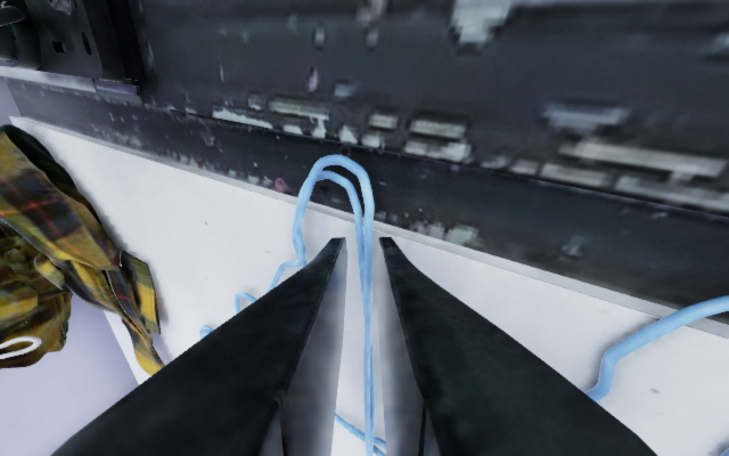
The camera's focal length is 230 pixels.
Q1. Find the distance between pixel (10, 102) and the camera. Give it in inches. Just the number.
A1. 13.1

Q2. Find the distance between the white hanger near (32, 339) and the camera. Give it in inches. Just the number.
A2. 10.2

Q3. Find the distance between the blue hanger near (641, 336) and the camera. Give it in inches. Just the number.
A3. 3.4

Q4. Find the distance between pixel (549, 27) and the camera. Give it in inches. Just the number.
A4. 2.8

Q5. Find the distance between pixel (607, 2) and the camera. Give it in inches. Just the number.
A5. 2.5

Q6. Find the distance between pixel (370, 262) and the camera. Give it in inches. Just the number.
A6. 4.2

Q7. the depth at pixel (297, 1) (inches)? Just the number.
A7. 3.9

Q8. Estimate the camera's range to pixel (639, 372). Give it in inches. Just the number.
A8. 3.8

